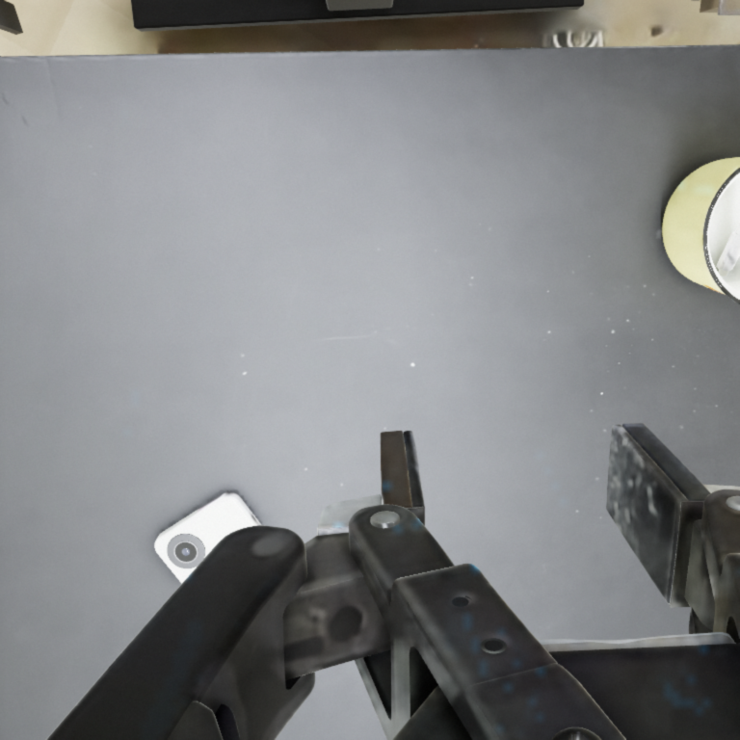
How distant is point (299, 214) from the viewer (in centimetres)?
53.0

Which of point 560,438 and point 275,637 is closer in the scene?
point 275,637

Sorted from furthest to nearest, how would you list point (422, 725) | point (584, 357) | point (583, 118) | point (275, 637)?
point (584, 357) > point (583, 118) > point (275, 637) > point (422, 725)

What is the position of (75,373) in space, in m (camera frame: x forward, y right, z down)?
(0.557, -0.212, 0.002)

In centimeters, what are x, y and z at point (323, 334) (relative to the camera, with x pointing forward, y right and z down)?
(55.1, -3.3, -2.5)

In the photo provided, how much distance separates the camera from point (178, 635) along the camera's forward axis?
0.098m

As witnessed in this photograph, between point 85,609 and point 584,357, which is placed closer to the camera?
point 584,357

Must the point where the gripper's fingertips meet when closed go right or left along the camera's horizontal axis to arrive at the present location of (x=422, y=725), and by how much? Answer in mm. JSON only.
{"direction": "left", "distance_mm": 25}

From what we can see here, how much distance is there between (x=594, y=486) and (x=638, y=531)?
1.461 ft

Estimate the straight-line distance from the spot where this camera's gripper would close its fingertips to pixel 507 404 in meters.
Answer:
0.398

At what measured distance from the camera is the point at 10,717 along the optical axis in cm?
62.8

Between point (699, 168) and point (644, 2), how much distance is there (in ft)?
2.654

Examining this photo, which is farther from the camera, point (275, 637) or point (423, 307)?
point (423, 307)

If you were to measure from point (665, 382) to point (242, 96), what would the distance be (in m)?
0.356

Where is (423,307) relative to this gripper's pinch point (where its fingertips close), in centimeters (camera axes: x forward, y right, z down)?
(37.4, 0.7, -6.5)

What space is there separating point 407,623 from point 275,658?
0.079ft

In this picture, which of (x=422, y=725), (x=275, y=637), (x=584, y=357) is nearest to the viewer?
(x=422, y=725)

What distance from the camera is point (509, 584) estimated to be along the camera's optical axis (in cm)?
60.0

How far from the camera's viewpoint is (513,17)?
1.180 m

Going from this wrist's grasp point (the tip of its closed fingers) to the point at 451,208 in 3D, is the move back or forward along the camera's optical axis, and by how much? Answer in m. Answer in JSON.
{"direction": "forward", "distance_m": 0.357}

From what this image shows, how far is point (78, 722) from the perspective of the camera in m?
0.085

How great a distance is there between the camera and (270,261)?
0.538 metres

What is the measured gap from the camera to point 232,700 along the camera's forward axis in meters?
0.099

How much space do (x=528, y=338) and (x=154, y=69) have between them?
31.1 centimetres

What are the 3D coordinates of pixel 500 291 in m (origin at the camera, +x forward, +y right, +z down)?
(0.544, 0.092, -0.055)

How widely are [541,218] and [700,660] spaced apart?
0.466 meters

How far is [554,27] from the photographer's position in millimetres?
1184
